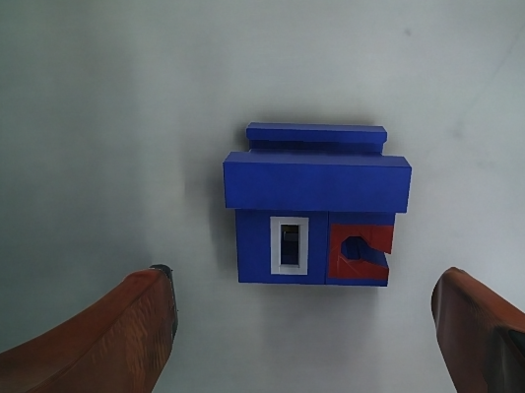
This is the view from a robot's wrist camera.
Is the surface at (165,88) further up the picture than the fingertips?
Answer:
Yes
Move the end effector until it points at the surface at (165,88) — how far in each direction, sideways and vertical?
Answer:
0.055 meters left and 0.051 meters up
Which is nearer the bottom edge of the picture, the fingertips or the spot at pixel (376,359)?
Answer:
The spot at pixel (376,359)
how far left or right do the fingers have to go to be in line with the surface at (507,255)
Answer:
0.078 meters right
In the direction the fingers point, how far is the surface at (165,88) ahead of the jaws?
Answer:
Around 0.062 meters
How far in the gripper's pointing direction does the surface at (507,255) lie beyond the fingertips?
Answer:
Around 0.039 meters
